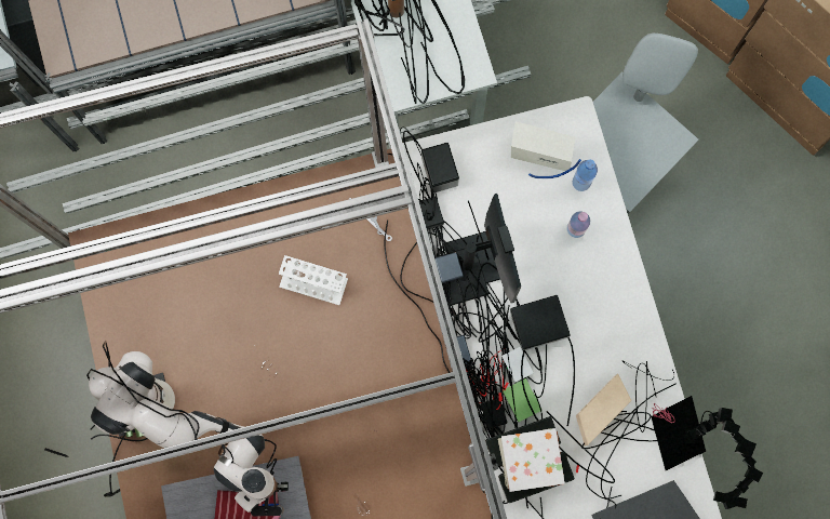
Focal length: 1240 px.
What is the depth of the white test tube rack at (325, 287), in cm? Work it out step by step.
Real size: about 23.9 cm
Edge pixels: (280, 270), (344, 290)
Apparent size = sqrt((344 - 280)^2 + (290 - 270)^2) = 67 px
Depth = focal length * real size / apparent size = 1240 * 23.9 / 67 = 442.3 cm
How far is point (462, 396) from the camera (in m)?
3.001
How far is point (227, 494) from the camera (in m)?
4.093
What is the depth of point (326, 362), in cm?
425.9
